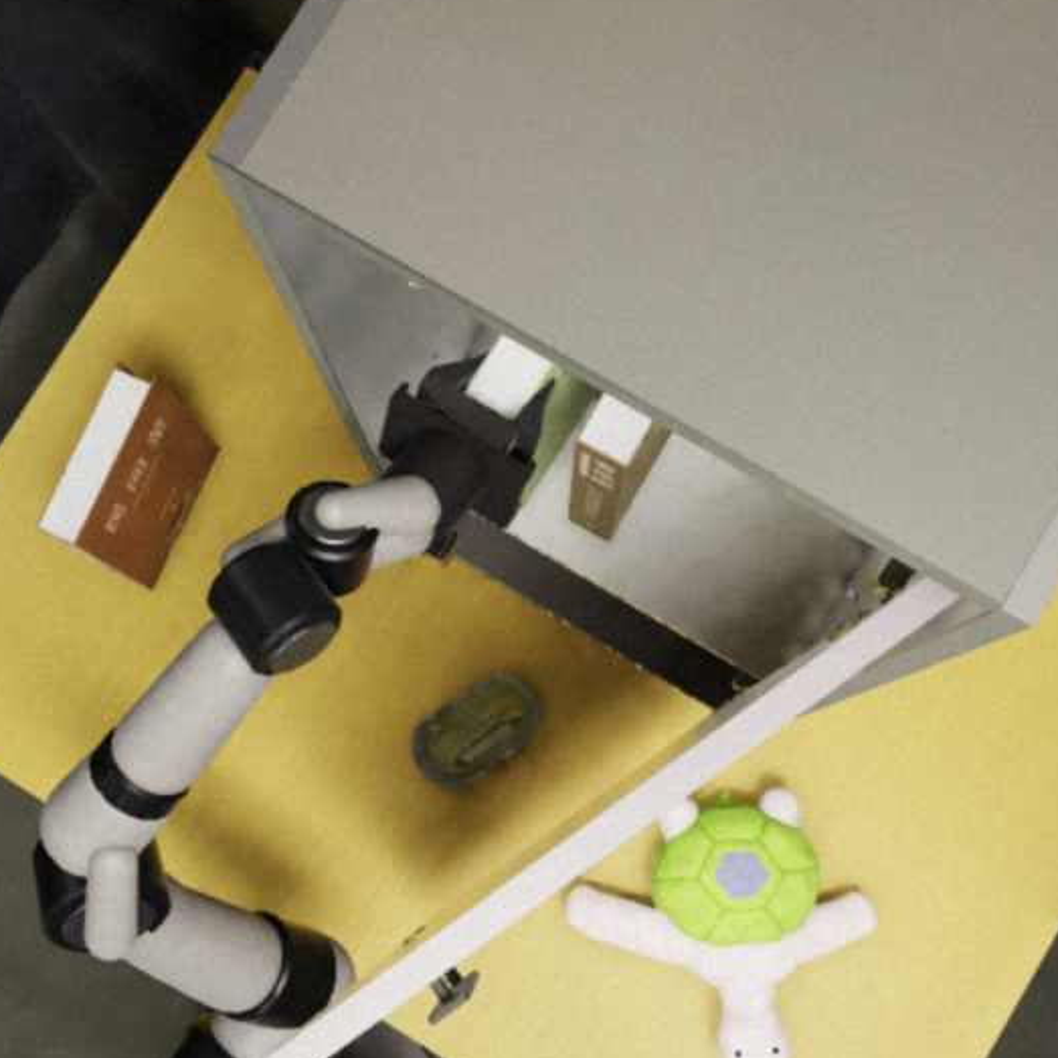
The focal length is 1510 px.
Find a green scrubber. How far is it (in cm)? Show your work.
Position in the image: (454, 727)
Opposite edges: (418, 769), (531, 694)
Size in pixels = √((531 − 418)² + (769 − 694)²) = 136 px
True size ≈ 13.9 cm
Depth = focal length × true size ÷ size in pixels = 1510 × 13.9 ÷ 136 = 154.3 cm
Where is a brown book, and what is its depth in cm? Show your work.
Position in the image: (110, 502)
Opposite edges: (93, 560), (173, 395)
Size in pixels = √((173 − 93)² + (560 − 395)²) = 183 px
True size ≈ 17.3 cm
Depth = focal length × true size ÷ size in pixels = 1510 × 17.3 ÷ 183 = 142.7 cm
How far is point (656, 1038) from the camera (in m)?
1.507
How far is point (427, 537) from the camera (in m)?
0.946
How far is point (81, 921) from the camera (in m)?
1.021
